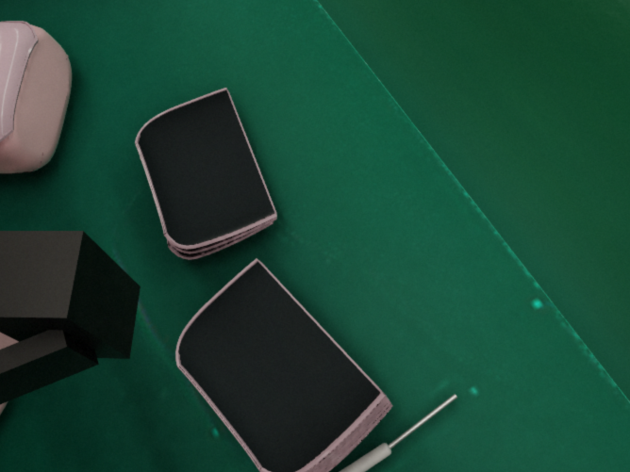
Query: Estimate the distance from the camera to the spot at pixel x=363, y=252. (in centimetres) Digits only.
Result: 41.2
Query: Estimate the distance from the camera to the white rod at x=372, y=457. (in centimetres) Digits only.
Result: 36.7
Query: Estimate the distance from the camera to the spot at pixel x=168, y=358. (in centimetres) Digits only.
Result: 42.4
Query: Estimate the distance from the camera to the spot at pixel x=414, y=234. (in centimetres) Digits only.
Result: 40.7
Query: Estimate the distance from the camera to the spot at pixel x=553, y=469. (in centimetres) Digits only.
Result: 34.9
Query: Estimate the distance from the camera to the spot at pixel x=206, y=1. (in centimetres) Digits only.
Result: 50.3
